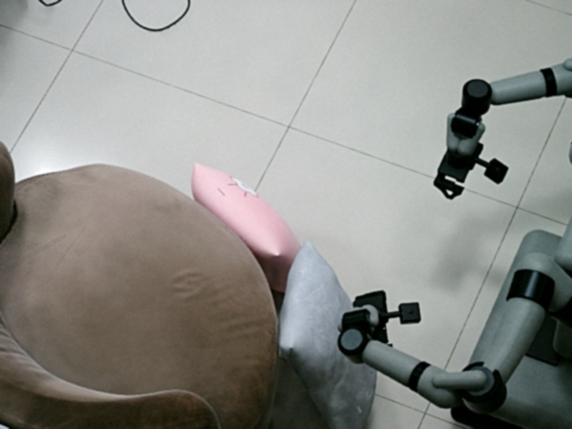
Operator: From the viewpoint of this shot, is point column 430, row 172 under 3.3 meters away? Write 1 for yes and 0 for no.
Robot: 0
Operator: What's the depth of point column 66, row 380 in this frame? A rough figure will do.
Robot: Close to 4.3 meters.
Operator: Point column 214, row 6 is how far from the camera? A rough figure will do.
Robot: Depth: 5.4 meters.
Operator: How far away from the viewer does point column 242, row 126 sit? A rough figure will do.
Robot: It's roughly 5.2 meters from the lens.
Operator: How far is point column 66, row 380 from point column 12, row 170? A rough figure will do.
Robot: Approximately 0.5 meters.
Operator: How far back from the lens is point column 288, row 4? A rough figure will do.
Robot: Its depth is about 5.4 meters.
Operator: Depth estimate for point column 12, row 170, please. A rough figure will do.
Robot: It's about 4.5 meters away.
